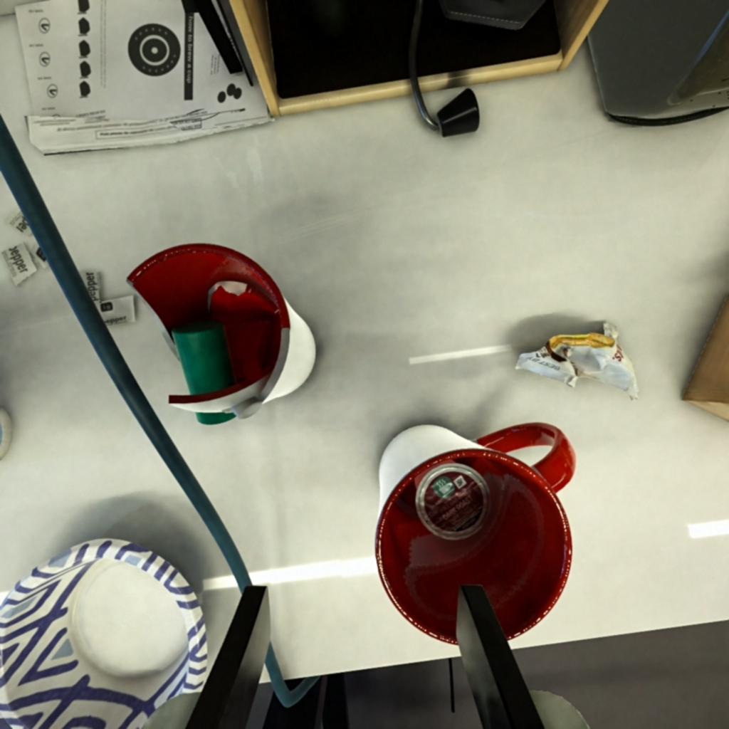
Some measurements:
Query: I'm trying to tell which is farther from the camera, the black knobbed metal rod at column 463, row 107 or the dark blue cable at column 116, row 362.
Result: The black knobbed metal rod.
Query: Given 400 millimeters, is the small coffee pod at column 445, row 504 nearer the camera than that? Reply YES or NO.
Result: YES.
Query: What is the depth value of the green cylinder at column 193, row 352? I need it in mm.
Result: 174 millimeters.
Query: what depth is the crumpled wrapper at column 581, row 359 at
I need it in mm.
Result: 229 millimeters.
